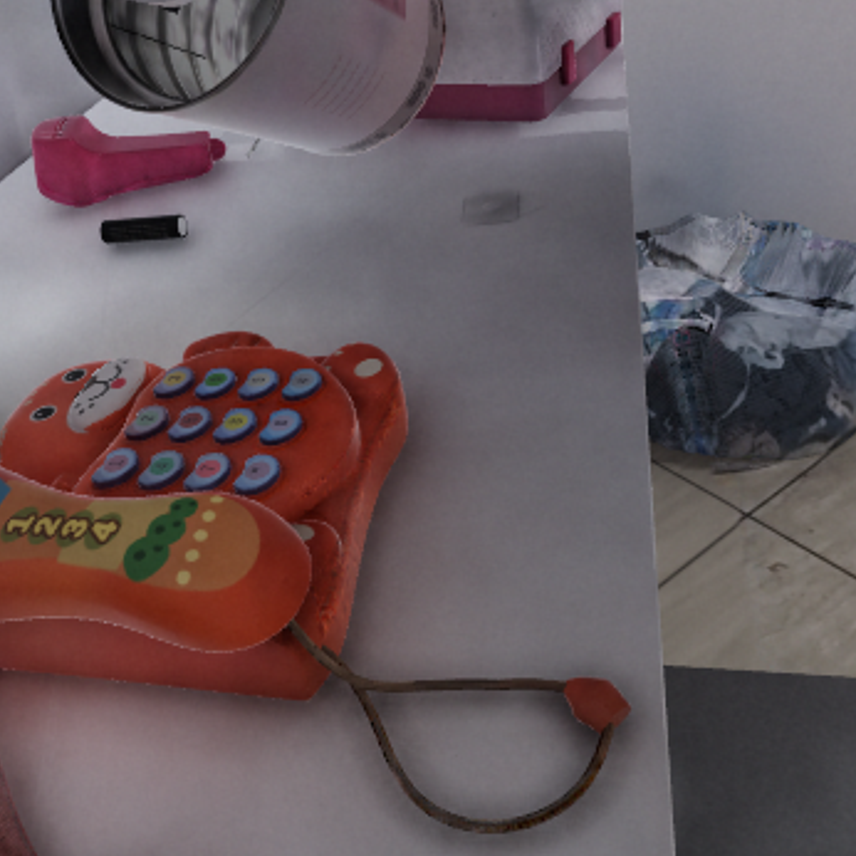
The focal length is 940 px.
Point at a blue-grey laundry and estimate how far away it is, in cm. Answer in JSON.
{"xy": [802, 347], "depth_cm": 154.1}
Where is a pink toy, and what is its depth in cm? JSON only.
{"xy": [119, 162], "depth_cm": 60.8}
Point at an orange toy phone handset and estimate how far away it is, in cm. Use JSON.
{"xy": [238, 572], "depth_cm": 23.6}
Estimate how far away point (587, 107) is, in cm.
60.1
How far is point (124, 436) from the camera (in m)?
0.319
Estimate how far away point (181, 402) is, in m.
0.331
